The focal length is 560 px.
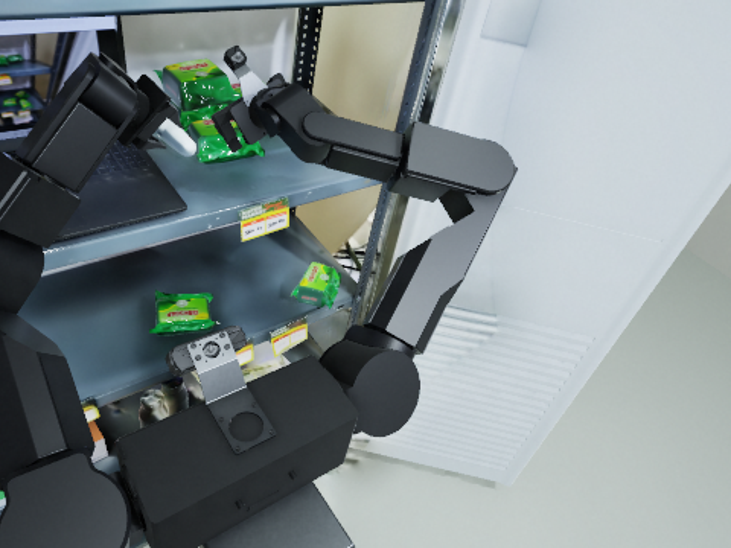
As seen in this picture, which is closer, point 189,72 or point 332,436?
point 332,436

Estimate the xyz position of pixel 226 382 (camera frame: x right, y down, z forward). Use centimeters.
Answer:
(-16.8, 13.1, 67.9)

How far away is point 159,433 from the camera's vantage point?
0.63 m

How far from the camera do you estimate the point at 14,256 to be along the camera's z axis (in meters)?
0.70

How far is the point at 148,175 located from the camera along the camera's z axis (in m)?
1.00

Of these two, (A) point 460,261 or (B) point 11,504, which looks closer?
(B) point 11,504

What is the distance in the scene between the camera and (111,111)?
737 millimetres

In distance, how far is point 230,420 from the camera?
65.7cm

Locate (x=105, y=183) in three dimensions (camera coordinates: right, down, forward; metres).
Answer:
(-0.443, -0.155, 0.961)

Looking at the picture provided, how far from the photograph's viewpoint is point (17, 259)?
0.70 metres

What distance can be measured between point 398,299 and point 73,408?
16.74 inches

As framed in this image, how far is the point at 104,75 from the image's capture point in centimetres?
71.8

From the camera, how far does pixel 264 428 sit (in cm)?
65.6

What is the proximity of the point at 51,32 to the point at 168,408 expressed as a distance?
32.86 inches

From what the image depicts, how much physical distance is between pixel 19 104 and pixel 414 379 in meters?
0.79

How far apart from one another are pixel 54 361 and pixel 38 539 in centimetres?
19.8

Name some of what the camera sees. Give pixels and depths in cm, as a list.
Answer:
- green packet (185, 87): 107.3 cm
- price card (273, 219): 107.2 cm
